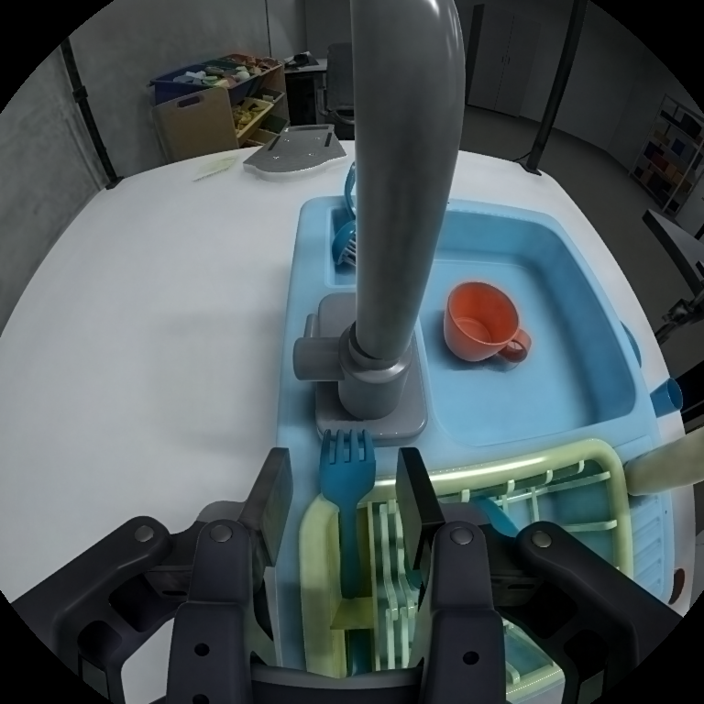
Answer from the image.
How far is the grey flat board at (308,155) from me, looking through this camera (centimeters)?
About 44.3 cm
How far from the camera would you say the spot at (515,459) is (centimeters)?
About 12.0 cm
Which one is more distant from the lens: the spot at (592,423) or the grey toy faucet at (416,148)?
The spot at (592,423)
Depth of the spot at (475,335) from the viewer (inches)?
About 9.3 in
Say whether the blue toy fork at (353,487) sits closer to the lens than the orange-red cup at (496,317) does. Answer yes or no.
Yes
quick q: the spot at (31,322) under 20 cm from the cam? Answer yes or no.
No
